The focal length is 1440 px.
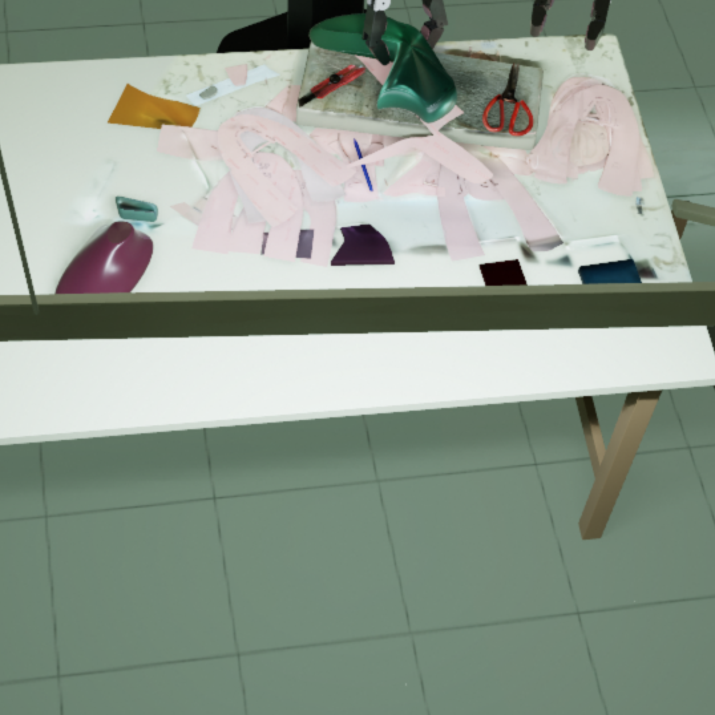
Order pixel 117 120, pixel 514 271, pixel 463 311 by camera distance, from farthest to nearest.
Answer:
pixel 117 120 → pixel 514 271 → pixel 463 311

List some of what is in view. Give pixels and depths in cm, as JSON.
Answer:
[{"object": "pink offcut sheet", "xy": [437, 141], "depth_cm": 286.8}]

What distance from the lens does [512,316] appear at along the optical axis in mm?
1640

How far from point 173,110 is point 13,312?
1.427 metres

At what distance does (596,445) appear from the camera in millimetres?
3170

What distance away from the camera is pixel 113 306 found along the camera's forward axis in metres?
1.599

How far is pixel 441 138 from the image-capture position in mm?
2873

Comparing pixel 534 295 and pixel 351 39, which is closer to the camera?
pixel 534 295

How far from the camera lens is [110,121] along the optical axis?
2.922 meters

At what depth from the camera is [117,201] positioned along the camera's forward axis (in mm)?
2770

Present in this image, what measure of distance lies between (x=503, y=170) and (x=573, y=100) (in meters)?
0.252

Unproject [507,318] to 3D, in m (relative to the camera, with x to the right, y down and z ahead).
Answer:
(0.171, -0.045, 1.640)

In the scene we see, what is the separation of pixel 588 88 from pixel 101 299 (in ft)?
5.561

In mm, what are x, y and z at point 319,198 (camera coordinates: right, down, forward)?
(-74, -310, 2832)

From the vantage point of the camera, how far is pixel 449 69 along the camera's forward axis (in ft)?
9.795

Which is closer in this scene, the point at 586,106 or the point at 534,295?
the point at 534,295

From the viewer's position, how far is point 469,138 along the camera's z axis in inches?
115.02

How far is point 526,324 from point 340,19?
4.721ft
